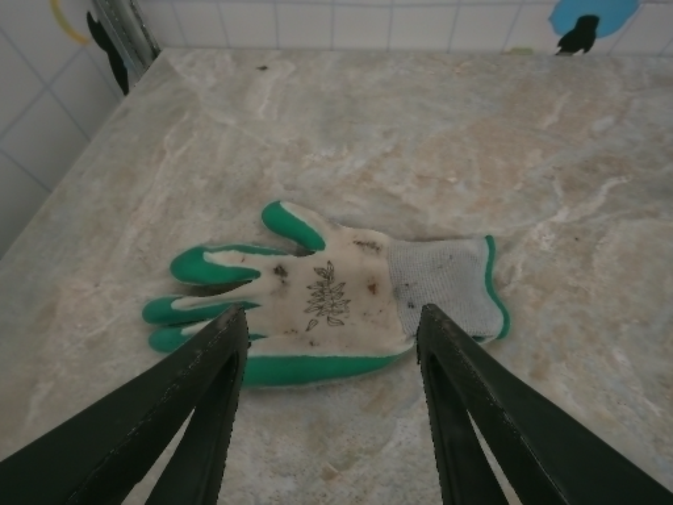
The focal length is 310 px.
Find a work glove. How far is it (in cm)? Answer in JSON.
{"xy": [338, 321], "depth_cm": 18.7}
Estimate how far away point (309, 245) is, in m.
0.224
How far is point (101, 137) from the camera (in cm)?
31.1
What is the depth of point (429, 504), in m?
0.153
